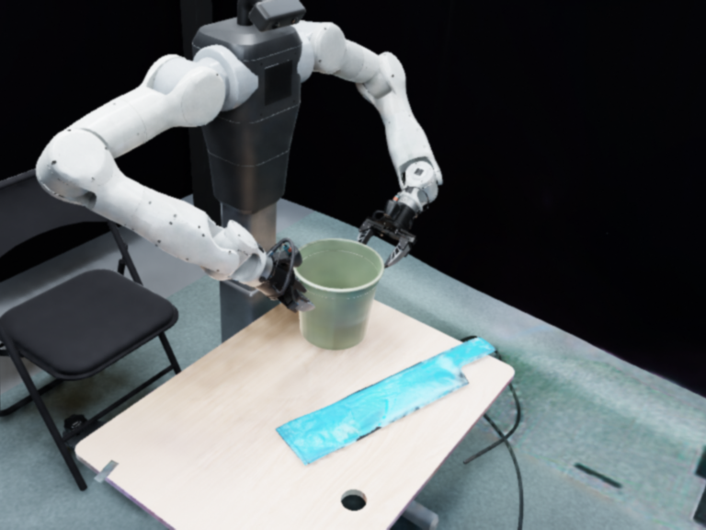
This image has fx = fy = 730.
Query: How much distance separates the camera from the flat blue sheet at (389, 408)?
Result: roughly 1.6m
Query: Who's farther from the camera here, pixel (51, 493) or pixel (142, 209)?
Result: pixel (51, 493)
Query: what's the real distance the folding chair at (115, 320) to the flat blue sheet at (389, 408)
Result: roughly 0.9m
Query: Pixel (666, 385) closer than 6m to the lens?
Result: yes
Query: Give the 3D distance separating pixel (666, 385) and pixel (666, 99).
Result: roughly 1.1m
Query: I'd like the distance from the camera to the folding chair at (115, 320).
Result: roughly 2.0m
Query: What distance separates pixel (676, 95) from the camera?
Result: roughly 2.0m
Query: Estimate, in the real 3D scene, the distance from pixel (483, 478) to pixel (676, 95).
Result: roughly 1.2m
